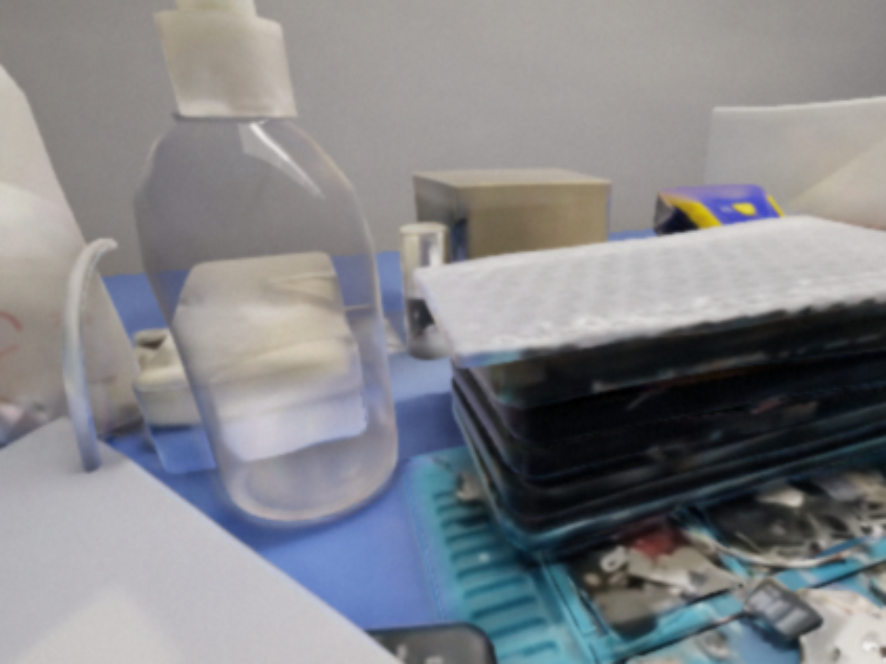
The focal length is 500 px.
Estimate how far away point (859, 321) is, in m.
0.139
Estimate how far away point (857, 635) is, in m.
0.108
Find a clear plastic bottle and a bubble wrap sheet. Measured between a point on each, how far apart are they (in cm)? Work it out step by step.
Clear plastic bottle: at (246, 273), depth: about 12.1 cm
Bubble wrap sheet: at (637, 304), depth: about 12.1 cm
Gap across the image: about 9.5 cm
Depth gap = 12.1 - 12.1 = 0.0 cm
Straight-line distance = sqrt(gap across the image^2 + depth gap^2) = sqrt(9.5^2 + 0.0^2) = 9.5 cm
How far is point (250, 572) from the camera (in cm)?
10.8
